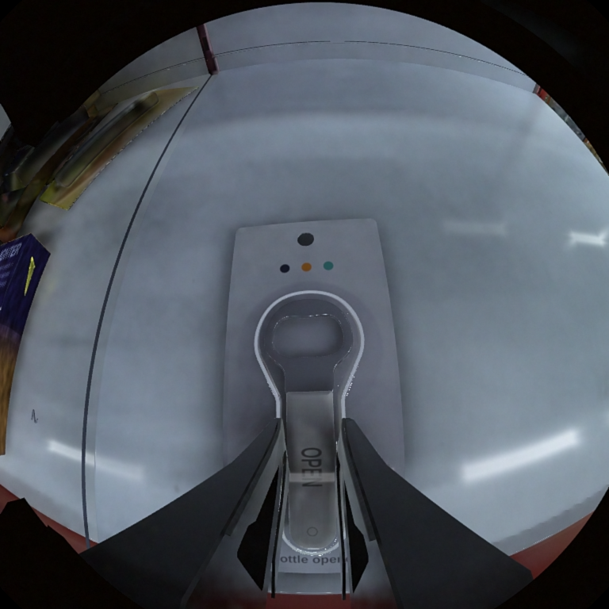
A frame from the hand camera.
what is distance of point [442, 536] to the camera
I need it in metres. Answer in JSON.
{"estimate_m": 0.032}
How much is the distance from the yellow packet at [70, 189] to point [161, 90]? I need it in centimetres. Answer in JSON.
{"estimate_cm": 19.3}
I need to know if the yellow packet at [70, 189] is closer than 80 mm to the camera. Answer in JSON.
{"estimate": false}
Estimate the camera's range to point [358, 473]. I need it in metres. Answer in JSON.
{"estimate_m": 0.058}
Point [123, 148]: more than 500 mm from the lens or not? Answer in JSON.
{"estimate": false}
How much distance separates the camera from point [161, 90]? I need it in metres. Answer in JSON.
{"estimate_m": 0.276}
